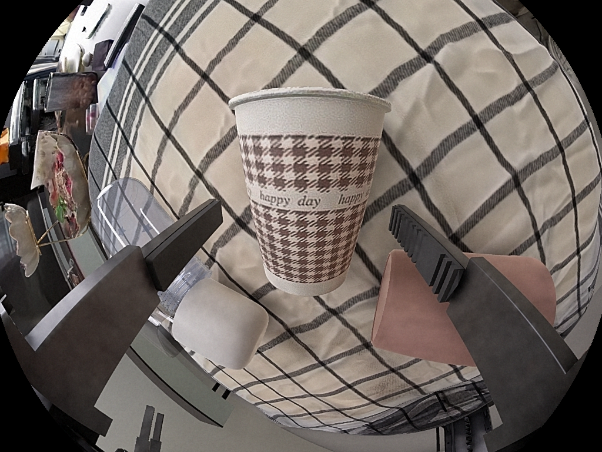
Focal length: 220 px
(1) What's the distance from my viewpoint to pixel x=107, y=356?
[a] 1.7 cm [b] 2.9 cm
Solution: b
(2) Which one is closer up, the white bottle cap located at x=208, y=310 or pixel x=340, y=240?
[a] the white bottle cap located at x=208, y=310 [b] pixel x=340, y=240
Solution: b
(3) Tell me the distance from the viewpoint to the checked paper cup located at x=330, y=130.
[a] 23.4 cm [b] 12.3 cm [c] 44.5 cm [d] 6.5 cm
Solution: d
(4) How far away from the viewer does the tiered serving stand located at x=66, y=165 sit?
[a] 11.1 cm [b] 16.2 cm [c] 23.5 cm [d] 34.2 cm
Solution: c
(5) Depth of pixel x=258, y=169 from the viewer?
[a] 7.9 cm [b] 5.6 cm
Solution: a
